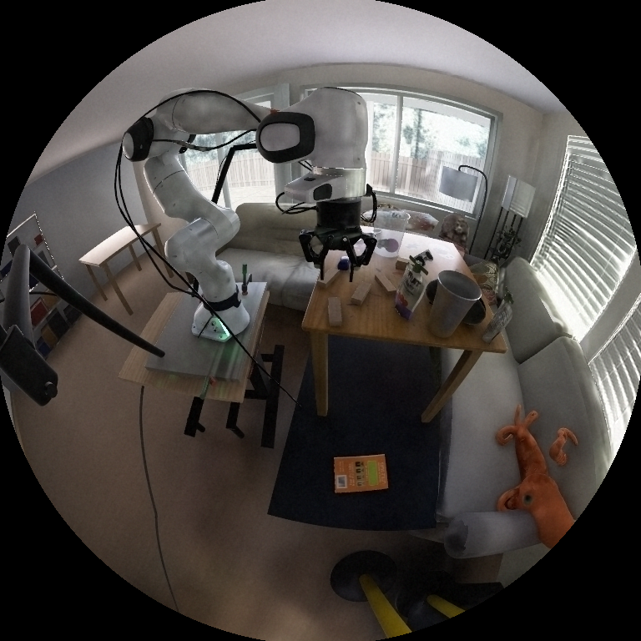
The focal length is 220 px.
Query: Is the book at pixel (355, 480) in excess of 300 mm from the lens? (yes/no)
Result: Yes.
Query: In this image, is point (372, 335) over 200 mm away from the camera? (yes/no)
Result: Yes.
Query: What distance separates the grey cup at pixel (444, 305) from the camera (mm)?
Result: Approximately 380 mm.
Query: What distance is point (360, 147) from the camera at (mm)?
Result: It's roughly 248 mm from the lens.
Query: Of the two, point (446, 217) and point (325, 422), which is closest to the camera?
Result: Looks like point (325, 422).
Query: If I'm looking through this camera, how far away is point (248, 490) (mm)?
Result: That's 934 mm.
